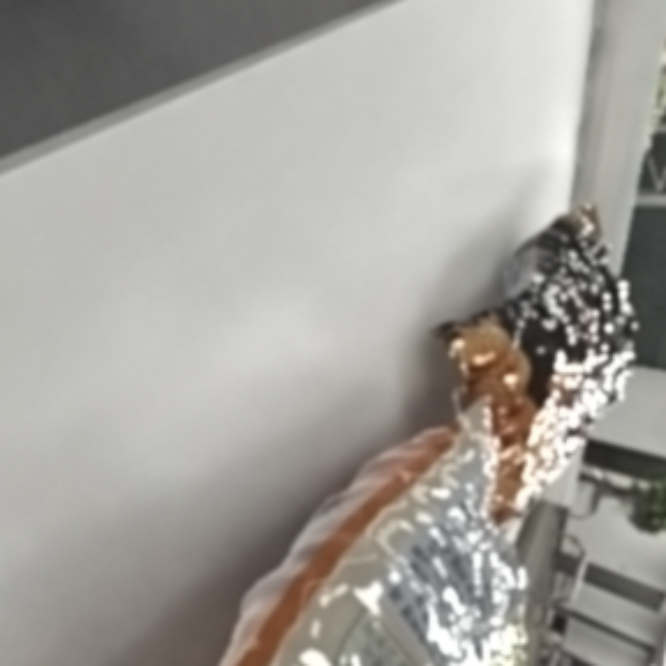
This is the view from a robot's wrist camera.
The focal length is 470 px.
Q: Work out how far the spot at pixel (657, 17) is from the camera's viewpoint. Tell me briefly.
A: 15.4 inches, roughly.
Q: Please give distance of the black snack bag at (574, 324) from the spot at pixel (657, 17). Tell me briefly.
A: Straight line: 10.4 inches.
Q: I want to know how far the spot at pixel (77, 581) is from the camera. Answer in a sentence.
A: That's 3.4 inches.
Q: Is the black snack bag at (574, 324) nearer the camera than the white divider strip at (602, 139) is?
A: yep
Q: For the log: distance between the spot at pixel (77, 581) and the white divider strip at (602, 139)? Answer in a sentence.
A: It comes to 19.0 inches.
Q: Check whether the spot at pixel (137, 278) lies at a greater depth than the spot at pixel (248, 311).
A: nope
Q: From the camera, how far is the spot at pixel (206, 519)? Tell me briefly.
A: Estimated at 4.7 inches.
